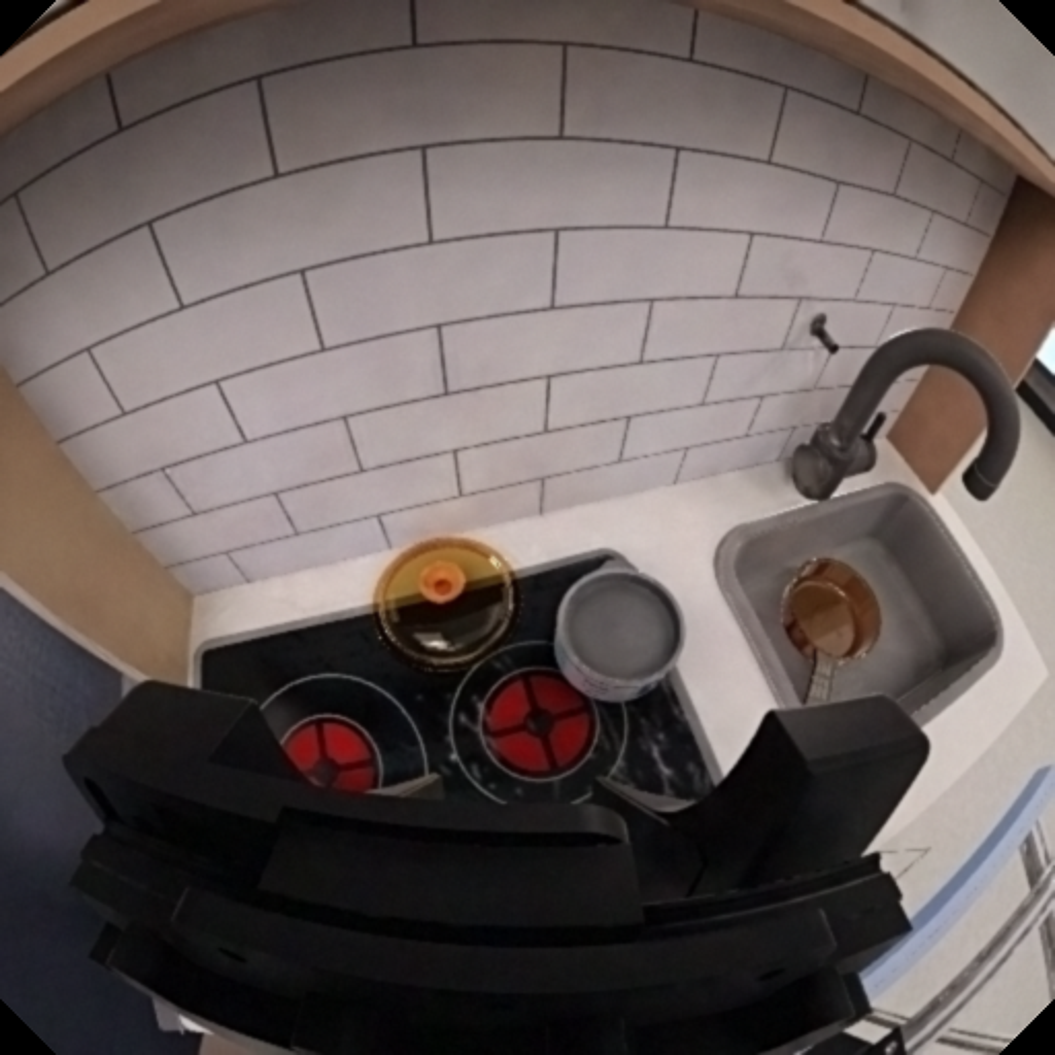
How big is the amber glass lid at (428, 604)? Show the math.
Real span ≈ 8.4 cm
Edge pixels: (373, 604), (521, 604)
Span in pixels = 521 − 373 = 148 px
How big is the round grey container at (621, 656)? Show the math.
Real span ≈ 6.9 cm
Edge pixels: (568, 679), (663, 585)
Span in pixels = √((663 − 568)² + (679 − 585)²) = 134 px
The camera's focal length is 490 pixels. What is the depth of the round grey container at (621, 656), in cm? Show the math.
Distance = focal length × real span / span in pixels = 490 × 6.9 / 134 = 25.2 cm
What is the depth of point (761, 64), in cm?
11.4
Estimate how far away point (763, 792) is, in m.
0.045
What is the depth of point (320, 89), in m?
0.098
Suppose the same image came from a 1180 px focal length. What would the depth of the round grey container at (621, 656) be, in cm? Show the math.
Distance = focal length × real span / span in pixels = 1180 × 6.9 / 134 = 60.8 cm
